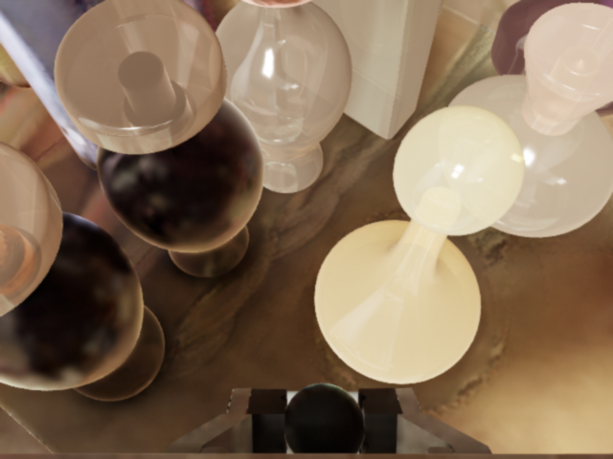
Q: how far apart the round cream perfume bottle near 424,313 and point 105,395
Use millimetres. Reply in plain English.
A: A straight line from the round cream perfume bottle near 424,313 to point 105,395 would be 139 mm long.
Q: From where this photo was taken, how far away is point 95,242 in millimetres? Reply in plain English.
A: Looking through the camera, point 95,242 is about 199 mm away.
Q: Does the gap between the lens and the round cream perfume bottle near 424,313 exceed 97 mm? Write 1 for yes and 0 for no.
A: 1
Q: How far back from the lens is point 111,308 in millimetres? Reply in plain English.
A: The z-distance from the camera to point 111,308 is 194 mm.
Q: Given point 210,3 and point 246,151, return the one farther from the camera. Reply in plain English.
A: Of point 210,3 and point 246,151, the camera is farther from point 210,3.
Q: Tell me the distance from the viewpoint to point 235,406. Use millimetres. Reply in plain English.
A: Point 235,406 has a depth from the camera of 151 mm.
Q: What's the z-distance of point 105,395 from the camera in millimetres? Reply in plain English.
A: The image puts point 105,395 at a depth of 257 mm.
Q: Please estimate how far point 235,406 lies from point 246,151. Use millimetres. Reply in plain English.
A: Point 246,151 lies at a distance from point 235,406 of about 96 mm.
